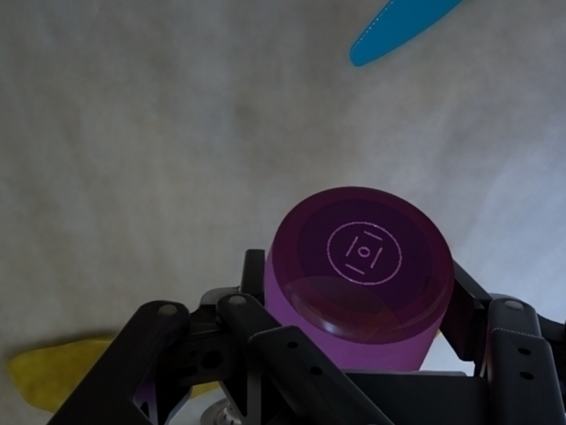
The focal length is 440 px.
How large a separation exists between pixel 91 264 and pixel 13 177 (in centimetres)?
6.5

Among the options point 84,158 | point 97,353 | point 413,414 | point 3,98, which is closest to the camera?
point 413,414

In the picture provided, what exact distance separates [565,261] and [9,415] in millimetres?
404

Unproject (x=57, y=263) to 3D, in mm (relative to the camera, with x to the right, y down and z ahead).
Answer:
(-125, 28, 235)

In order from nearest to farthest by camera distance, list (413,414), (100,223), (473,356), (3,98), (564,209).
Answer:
1. (413,414)
2. (473,356)
3. (3,98)
4. (100,223)
5. (564,209)

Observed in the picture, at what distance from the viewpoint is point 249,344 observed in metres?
0.097

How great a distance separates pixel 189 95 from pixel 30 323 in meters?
0.189

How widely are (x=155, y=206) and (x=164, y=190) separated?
0.012 meters

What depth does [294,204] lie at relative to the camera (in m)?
0.229

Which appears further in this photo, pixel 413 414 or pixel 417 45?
pixel 417 45

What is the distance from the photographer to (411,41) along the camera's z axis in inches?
7.06

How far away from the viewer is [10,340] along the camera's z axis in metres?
0.274

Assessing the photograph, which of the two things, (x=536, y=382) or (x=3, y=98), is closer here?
(x=536, y=382)

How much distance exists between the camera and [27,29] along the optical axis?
15.6 centimetres

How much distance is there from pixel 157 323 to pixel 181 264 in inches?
5.77

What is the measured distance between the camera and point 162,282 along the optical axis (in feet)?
0.844

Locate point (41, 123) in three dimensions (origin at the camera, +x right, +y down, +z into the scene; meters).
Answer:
(-0.101, -0.037, 0.180)

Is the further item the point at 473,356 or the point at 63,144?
the point at 63,144

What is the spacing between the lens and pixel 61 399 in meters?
0.303

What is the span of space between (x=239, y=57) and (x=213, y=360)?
11.7 centimetres

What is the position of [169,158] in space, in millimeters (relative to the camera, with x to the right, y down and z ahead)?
(-53, -25, 201)

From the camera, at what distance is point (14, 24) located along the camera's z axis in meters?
0.154

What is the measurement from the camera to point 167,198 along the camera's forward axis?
0.708 feet
